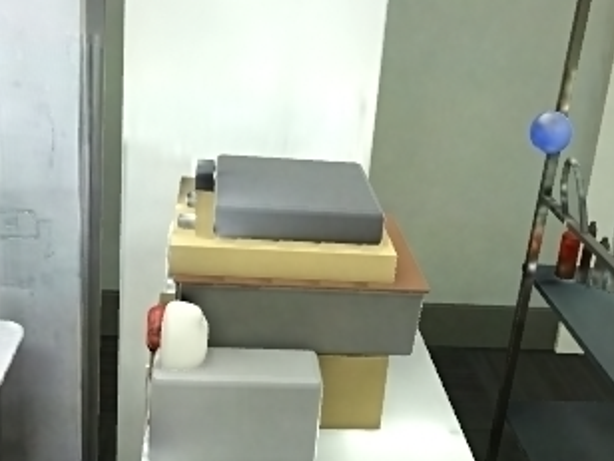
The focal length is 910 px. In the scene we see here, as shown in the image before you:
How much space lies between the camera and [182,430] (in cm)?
117.2

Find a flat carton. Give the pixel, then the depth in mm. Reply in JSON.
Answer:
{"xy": [347, 260], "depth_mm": 1206}

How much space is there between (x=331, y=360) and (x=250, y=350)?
4.69 inches

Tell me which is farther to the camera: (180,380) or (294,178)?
(294,178)

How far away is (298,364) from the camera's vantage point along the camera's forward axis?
1.204 m

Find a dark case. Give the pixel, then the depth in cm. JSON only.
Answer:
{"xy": [284, 206], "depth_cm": 120.4}

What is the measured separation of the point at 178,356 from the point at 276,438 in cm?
16.8

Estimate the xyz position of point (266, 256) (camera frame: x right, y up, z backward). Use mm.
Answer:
(-54, -34, -1195)

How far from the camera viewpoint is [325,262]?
3.953 feet

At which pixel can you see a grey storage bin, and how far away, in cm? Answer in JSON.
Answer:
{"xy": [238, 316], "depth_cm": 122.0}

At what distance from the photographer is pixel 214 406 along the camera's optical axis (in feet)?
3.818

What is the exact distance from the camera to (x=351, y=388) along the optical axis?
4.220 feet

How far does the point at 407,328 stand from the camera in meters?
1.250

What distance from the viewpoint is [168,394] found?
45.36 inches

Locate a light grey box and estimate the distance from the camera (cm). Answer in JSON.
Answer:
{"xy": [286, 396], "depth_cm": 116.7}

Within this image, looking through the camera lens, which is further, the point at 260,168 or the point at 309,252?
the point at 260,168

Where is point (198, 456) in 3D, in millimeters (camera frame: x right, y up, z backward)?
(-140, -292, -1188)

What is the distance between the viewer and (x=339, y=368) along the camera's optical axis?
127.3 centimetres

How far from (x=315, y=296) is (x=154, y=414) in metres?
0.256

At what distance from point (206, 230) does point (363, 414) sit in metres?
0.348
